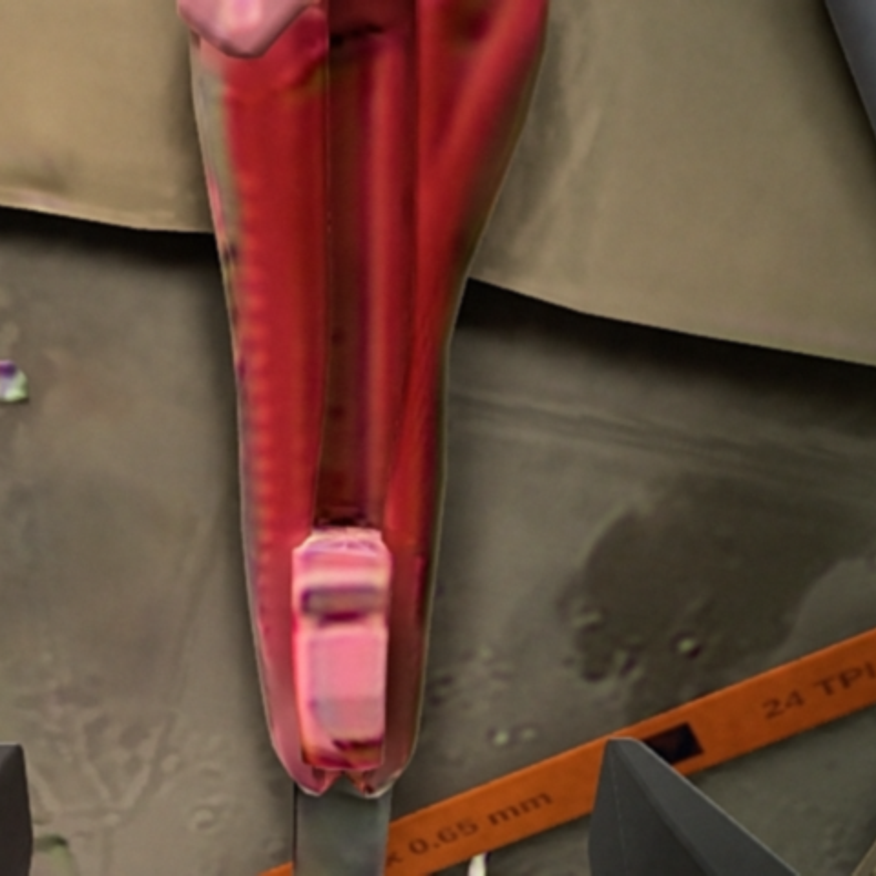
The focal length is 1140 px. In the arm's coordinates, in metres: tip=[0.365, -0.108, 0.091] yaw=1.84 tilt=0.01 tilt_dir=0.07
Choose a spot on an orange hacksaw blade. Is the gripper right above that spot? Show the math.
Orange hacksaw blade: at (811, 698)
Going straight down, the gripper lands at: (326, 464)
Gap right in the picture ≈ 0.083 m
Gap up in the picture ≈ -0.044 m
Picture right, in the arm's axes = (cos(yaw), sin(yaw)) = (cos(1.84), sin(1.84)) = (-0.266, 0.964)
Picture up, in the arm's axes = (-sin(yaw), cos(yaw)) = (-0.964, -0.266)
Move = gap right × picture right + gap up × picture up = 0.083 × (-0.266, 0.964) + (-0.044) × (-0.964, -0.266) = (0.020, 0.092) m
New position = tip + move = (0.365, -0.108) + (0.020, 0.092) = (0.385, -0.016) m
Length of the move = √(0.020² + 0.092²) = 0.094 m
Lined up (within 0.02 m)? 0.094 ≥ 0.02, so no
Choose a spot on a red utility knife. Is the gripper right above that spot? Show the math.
Red utility knife: at (427, 119)
Going straight down, the gripper lands at: (326, 464)
Gap right in the picture ≈ 0.011 m
Gap up in the picture ≈ 0.053 m
Picture right, in the arm's axes = (cos(yaw), sin(yaw)) = (cos(1.84), sin(1.84)) = (-0.266, 0.964)
Picture up, in the arm's axes = (-sin(yaw), cos(yaw)) = (-0.964, -0.266)
Move = gap right × picture right + gap up × picture up = 0.011 × (-0.266, 0.964) + 0.053 × (-0.964, -0.266) = (-0.054, -0.003) m
New position = tip + move = (0.365, -0.108) + (-0.054, -0.003) = (0.311, -0.111) m
Length of the move = √((-0.054)² + (-0.003)²) = 0.054 m
Lined up (within 0.02 m)? 0.054 ≥ 0.02, so no
